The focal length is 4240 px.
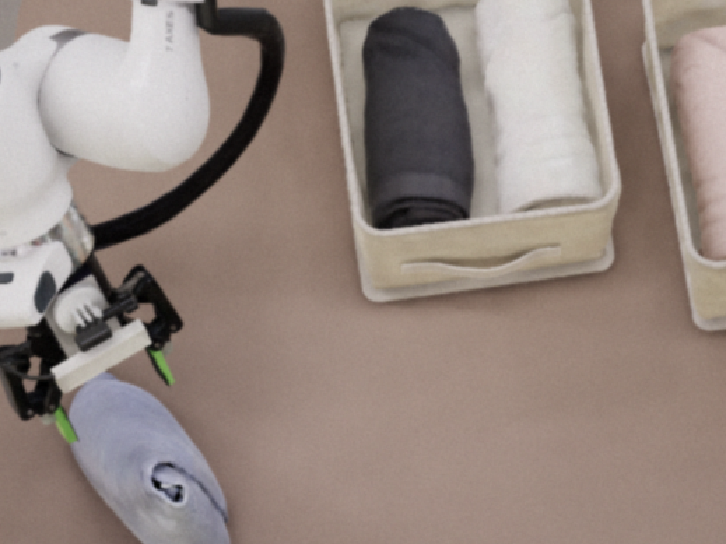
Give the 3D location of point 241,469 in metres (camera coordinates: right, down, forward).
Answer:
(-0.102, 0.166, 3.560)

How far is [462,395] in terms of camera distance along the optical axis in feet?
11.72

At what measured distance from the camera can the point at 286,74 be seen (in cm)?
370.8

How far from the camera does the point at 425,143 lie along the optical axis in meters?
3.58

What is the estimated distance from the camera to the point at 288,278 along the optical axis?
362.8 cm

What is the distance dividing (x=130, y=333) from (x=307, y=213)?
1.419 feet

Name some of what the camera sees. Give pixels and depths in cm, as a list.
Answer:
- dark gray rolled towel (417, 178): 356.0 cm
- white rolled towel (508, 16): 361.7 cm

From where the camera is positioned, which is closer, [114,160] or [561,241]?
[114,160]

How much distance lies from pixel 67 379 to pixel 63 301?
0.07m

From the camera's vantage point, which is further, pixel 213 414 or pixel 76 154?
pixel 213 414

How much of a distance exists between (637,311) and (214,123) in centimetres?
40.8

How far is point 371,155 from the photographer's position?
11.803 ft

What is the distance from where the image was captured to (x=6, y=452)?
3580 mm

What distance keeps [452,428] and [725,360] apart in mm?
237

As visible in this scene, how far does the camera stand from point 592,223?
3.52 meters

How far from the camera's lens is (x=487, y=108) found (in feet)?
12.04

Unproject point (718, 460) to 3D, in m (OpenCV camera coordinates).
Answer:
(0.296, 0.157, 3.534)
